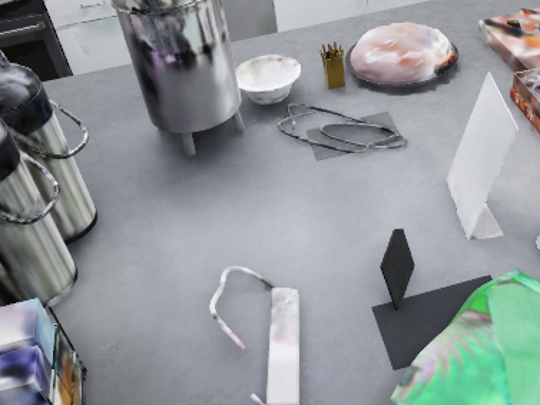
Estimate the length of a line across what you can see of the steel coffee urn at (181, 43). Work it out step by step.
Physical size: about 21.8 cm
Endpoints: (131, 61), (227, 28)
Size in pixels = sqrt((227 - 131)^2 + (61 - 28)^2) = 102 px
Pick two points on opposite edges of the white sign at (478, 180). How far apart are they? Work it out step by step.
Physical size: about 30.2 cm
Endpoints: (470, 240), (492, 80)
Size in pixels = sqrt((492 - 470)^2 + (240 - 80)^2) = 162 px
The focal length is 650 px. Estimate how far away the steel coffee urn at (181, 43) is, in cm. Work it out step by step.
Distance = focal length * physical size / size in pixels = 650 * 21.8 / 102 = 138.9 cm
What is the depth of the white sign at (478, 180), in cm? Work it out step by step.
Distance = focal length * physical size / size in pixels = 650 * 30.2 / 162 = 121.2 cm
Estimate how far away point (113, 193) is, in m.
1.459
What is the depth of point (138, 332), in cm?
115.4
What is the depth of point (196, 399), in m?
1.039
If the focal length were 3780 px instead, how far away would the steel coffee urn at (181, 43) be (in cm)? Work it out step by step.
Distance = focal length * physical size / size in pixels = 3780 * 21.8 / 102 = 807.9 cm
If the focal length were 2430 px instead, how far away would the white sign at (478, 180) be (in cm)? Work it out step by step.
Distance = focal length * physical size / size in pixels = 2430 * 30.2 / 162 = 453.0 cm
